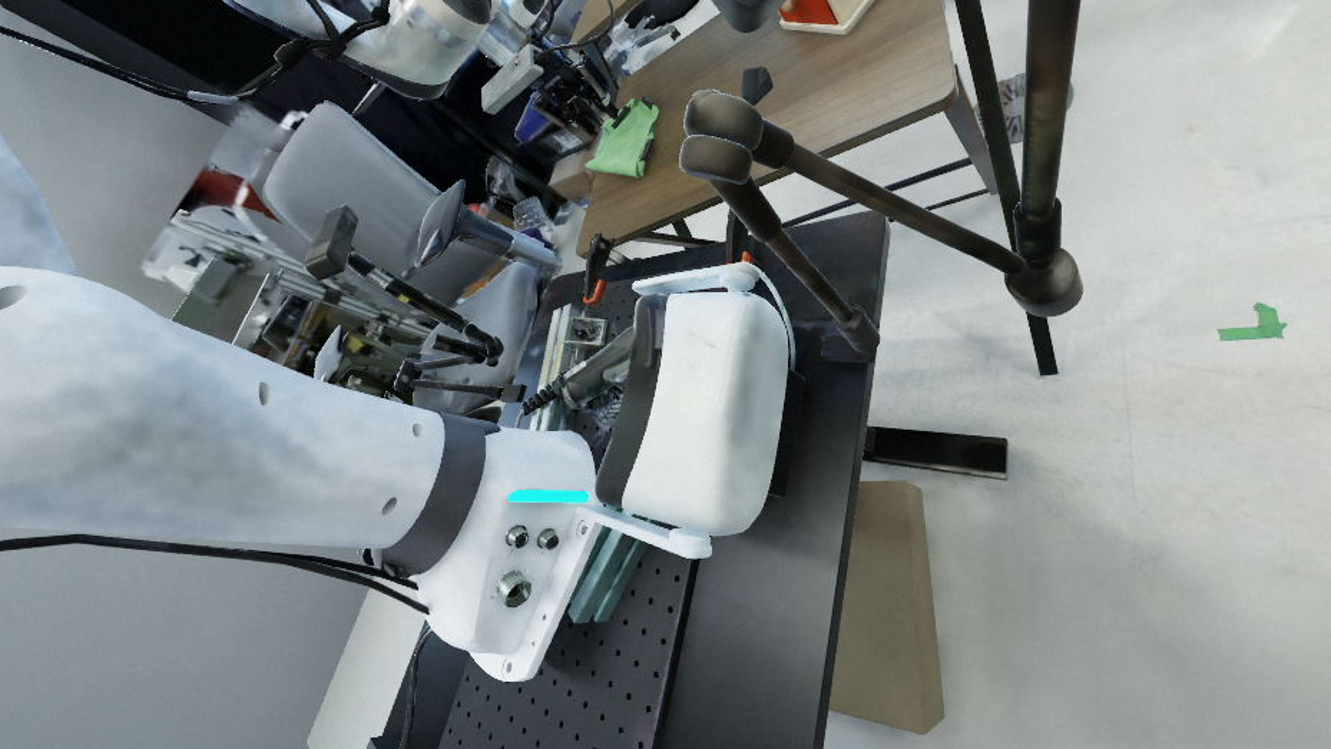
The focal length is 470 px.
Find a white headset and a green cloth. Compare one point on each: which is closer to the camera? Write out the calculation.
White headset: at (689, 451), depth ≈ 29.8 cm
Green cloth: at (628, 145), depth ≈ 85.8 cm
Compare the depths: 29.8 < 85.8
Closer to the camera: white headset
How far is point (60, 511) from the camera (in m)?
0.212
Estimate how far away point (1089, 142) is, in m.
1.069
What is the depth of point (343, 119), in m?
1.197
